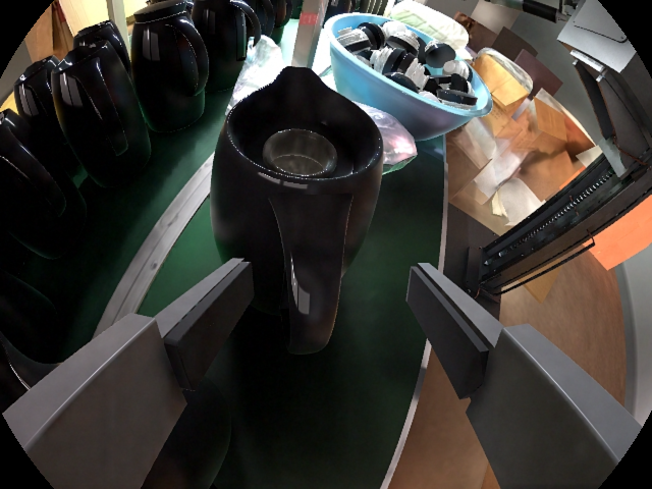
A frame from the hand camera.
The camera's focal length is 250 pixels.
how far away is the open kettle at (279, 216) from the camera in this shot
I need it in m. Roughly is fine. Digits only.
0.10
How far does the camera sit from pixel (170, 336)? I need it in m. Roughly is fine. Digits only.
0.04
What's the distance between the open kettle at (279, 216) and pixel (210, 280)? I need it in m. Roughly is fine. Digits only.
0.04
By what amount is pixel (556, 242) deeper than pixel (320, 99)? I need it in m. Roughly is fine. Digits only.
0.32
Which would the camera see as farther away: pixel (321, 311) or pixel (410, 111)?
pixel (410, 111)
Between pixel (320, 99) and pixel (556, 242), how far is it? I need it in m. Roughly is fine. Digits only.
0.69
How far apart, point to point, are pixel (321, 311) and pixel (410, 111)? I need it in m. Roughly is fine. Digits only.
0.37
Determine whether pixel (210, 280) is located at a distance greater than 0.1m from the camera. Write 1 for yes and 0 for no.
0
